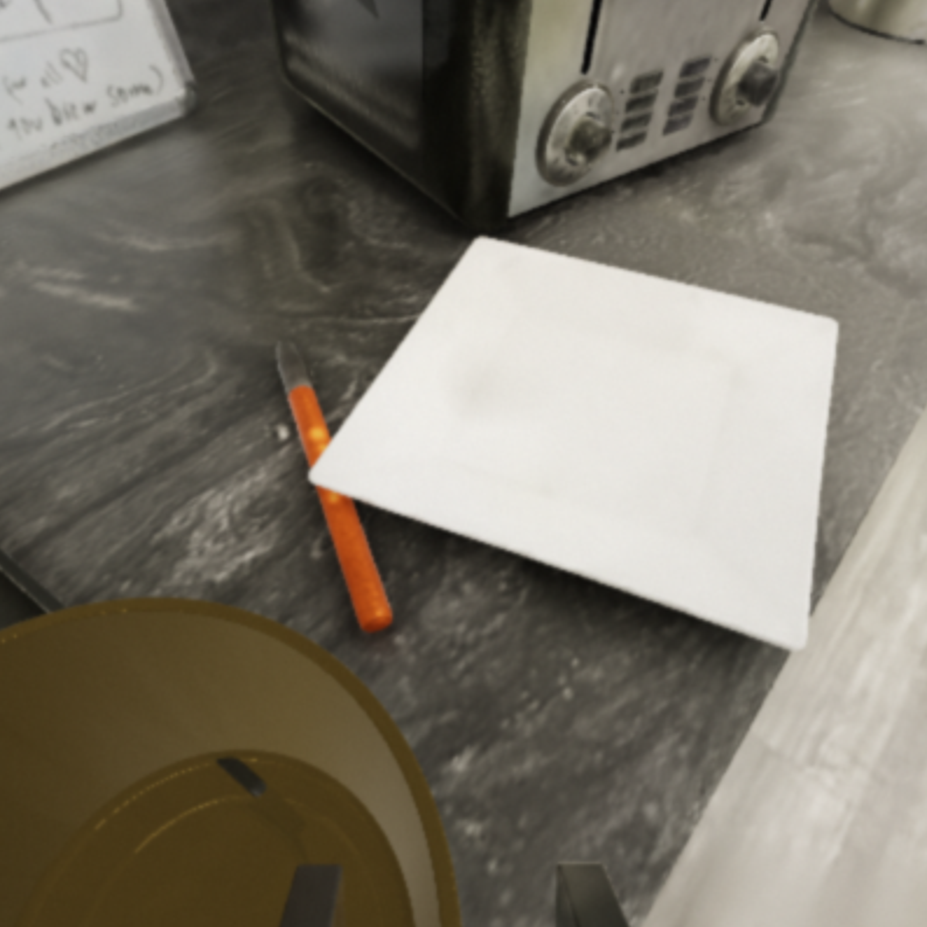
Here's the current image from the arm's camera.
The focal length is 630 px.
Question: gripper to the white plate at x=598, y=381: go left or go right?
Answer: right

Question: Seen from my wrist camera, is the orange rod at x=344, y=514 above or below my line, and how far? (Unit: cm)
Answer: up 5

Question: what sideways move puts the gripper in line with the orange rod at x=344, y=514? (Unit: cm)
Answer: left 3

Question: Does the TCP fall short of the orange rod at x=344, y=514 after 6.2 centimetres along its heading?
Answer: yes

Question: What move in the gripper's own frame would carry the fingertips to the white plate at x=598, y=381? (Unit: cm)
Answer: right 8, up 11, forward 20

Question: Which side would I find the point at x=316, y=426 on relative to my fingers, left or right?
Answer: left

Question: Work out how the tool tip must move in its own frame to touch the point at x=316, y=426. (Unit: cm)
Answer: left 5, up 9, forward 18

